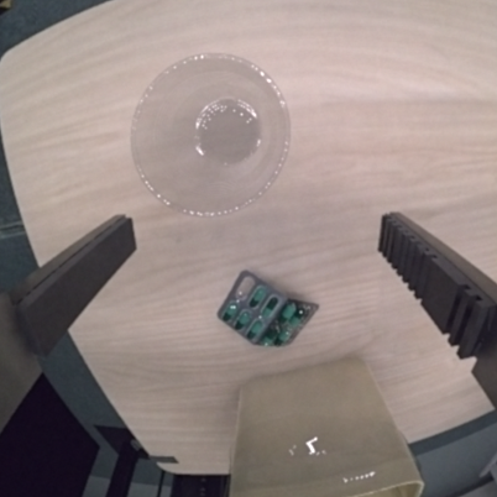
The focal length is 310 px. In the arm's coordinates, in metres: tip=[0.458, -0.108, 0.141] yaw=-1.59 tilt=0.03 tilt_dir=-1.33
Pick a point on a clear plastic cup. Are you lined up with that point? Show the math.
Clear plastic cup: at (237, 151)
Where the gripper would land: (255, 169)
Error right in the picture: about -0.012 m
Error up in the picture: about 0.014 m
Picture right, in the arm's axes = (cos(yaw), sin(yaw)) = (cos(-1.59), sin(-1.59)) = (-0.019, -1.000)
Picture up, in the arm's axes = (-sin(yaw), cos(yaw)) = (1.000, -0.019)
Move = error right * picture right + error up * picture up = -0.012 * (-0.019, -1.000) + 0.014 * (1.000, -0.019) = (0.014, 0.012) m
Goal = tip + move = (0.458, -0.108) + (0.014, 0.012) = (0.472, -0.096) m
Length of the move = sqrt(0.014^2 + 0.012^2) = 0.018 m
Lined up (within 0.02 m)? 0.018 < 0.02, so yes
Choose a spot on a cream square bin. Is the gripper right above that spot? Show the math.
Cream square bin: at (288, 464)
Where the gripper would land: (255, 169)
Error right in the picture: about 0.020 m
Error up in the picture: about -0.192 m
Picture right, in the arm's axes = (cos(yaw), sin(yaw)) = (cos(-1.59), sin(-1.59)) = (-0.019, -1.000)
Picture up, in the arm's axes = (-sin(yaw), cos(yaw)) = (1.000, -0.019)
Move = error right * picture right + error up * picture up = 0.020 * (-0.019, -1.000) + (-0.192) * (1.000, -0.019) = (-0.192, -0.016) m
Goal = tip + move = (0.458, -0.108) + (-0.192, -0.016) = (0.266, -0.124) m
Length of the move = sqrt((-0.192)^2 + (-0.016)^2) = 0.193 m
Lined up (within 0.02 m)? 0.193 >= 0.02, so no
